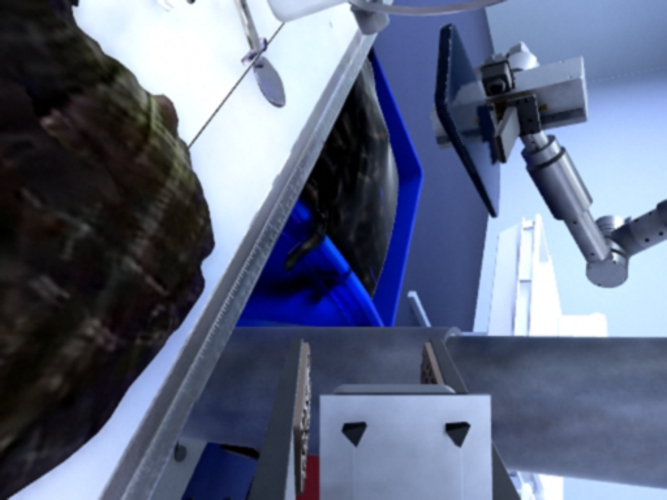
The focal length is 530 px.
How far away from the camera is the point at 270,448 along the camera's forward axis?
132 mm

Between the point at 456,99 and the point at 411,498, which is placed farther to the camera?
the point at 456,99

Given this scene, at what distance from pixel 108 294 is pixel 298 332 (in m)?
0.392

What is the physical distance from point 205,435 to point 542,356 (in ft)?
1.404

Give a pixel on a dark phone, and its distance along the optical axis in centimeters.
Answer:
[461, 100], 37.1 centimeters

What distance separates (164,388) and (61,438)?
0.073m

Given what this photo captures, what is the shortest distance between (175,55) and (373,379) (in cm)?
36.6

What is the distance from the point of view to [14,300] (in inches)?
9.29

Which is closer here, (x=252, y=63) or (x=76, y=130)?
(x=76, y=130)

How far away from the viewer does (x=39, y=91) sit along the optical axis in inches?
10.01

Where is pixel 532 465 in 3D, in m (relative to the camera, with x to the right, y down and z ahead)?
(0.189, 0.205, 0.501)

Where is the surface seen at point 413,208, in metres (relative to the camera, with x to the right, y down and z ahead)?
(0.240, -0.123, 1.583)

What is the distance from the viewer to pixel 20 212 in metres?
0.242

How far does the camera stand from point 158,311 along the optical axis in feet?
1.024

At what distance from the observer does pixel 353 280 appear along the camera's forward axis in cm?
116.1

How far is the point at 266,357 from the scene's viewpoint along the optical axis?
63.2 cm

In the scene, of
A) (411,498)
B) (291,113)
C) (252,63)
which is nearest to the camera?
(411,498)

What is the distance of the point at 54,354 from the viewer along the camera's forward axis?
25.0 cm
